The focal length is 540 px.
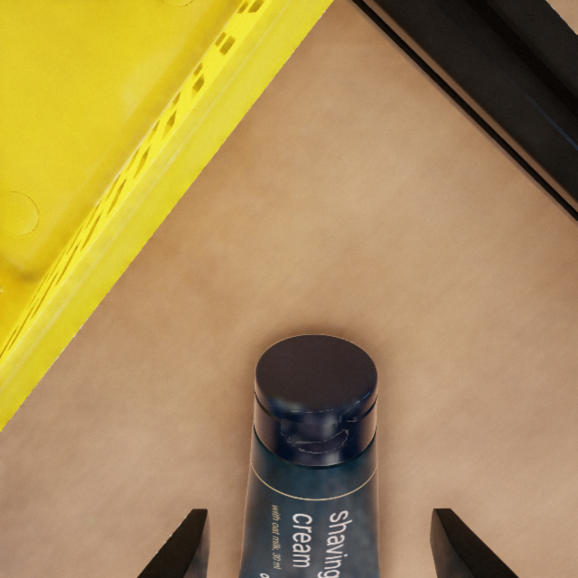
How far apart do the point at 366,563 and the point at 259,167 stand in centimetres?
11.0

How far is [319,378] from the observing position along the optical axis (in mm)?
117

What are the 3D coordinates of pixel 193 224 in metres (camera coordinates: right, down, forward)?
(-0.023, -0.015, 0.128)

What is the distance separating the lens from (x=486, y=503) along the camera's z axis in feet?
0.519

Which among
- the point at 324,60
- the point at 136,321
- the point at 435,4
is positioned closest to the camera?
the point at 435,4

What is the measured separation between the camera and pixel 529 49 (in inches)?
3.87

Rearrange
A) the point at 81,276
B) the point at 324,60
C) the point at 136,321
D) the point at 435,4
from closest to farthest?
1. the point at 81,276
2. the point at 435,4
3. the point at 324,60
4. the point at 136,321

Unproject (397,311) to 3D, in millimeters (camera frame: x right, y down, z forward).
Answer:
(28, 6, 137)

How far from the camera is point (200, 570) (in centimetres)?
12.1

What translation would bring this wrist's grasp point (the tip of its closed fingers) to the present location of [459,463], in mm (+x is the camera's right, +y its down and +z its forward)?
(40, -10, 16)

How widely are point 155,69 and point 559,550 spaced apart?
175mm

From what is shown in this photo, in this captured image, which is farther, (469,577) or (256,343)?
(256,343)

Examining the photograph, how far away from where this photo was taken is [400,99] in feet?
0.391

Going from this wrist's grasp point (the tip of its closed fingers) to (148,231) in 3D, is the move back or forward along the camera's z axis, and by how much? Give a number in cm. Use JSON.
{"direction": "back", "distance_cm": 6.9}

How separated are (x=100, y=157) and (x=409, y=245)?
0.074 m

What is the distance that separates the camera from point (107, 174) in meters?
0.121

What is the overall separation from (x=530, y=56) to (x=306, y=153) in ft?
0.159

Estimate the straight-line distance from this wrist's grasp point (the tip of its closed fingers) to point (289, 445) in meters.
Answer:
0.035

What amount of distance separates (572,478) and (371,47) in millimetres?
130

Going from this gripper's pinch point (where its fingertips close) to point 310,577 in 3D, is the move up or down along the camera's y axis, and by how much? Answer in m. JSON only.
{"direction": "down", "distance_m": 0.020}

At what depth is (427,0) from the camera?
0.310 feet

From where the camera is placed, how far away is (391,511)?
15.9 cm

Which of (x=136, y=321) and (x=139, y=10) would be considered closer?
(x=139, y=10)

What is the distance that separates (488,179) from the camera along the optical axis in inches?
4.94

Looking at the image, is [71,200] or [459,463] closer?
[71,200]

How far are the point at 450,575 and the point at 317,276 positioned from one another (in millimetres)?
74

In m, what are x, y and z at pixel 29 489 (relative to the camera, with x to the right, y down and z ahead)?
(-0.074, 0.057, 0.154)
